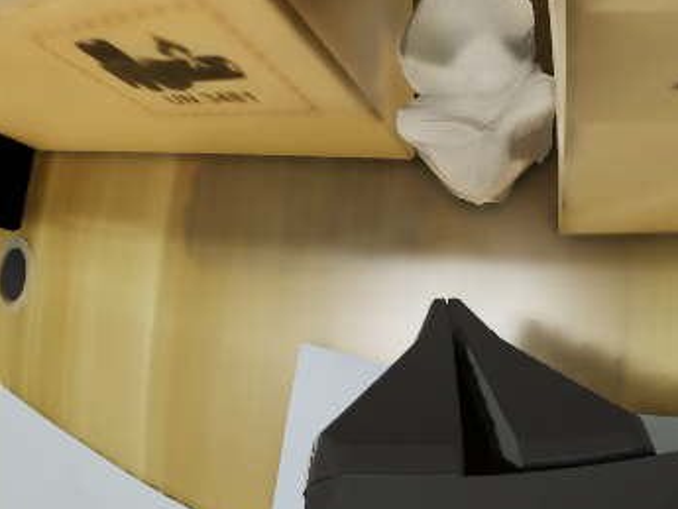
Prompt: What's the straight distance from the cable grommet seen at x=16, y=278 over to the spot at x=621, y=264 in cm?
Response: Roughly 41.2 cm.

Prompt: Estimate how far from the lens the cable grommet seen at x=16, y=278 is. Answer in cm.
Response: Depth: 35.4 cm.

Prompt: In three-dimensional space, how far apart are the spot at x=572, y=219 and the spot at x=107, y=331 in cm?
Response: My estimate is 27.6 cm.

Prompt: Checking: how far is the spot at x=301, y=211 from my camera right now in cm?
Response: Estimated at 26.0 cm.

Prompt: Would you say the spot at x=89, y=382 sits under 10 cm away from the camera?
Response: no

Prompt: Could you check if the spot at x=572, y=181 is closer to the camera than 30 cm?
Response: yes

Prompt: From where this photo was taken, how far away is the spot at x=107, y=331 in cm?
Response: Somewhere near 30.4 cm.

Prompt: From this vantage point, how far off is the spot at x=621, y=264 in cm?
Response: Maybe 19.6 cm.

